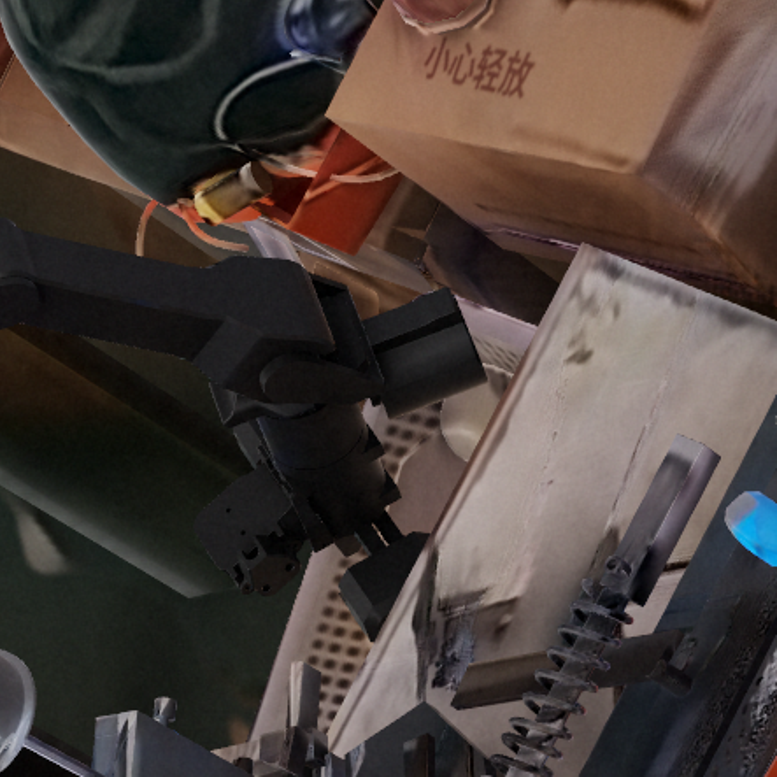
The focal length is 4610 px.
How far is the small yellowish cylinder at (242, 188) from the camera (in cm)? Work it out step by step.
Actual span ≈ 5.0 cm
Endpoints: (200, 213), (268, 173)
Span in the image = √((268 - 200)² + (213 - 173)²) = 79 px
Distance = focal length × actual span / span in the image = 4610 × 5.0 / 79 = 291.8 cm
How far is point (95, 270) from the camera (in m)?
2.477
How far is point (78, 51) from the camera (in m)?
2.890
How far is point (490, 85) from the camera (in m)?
2.727
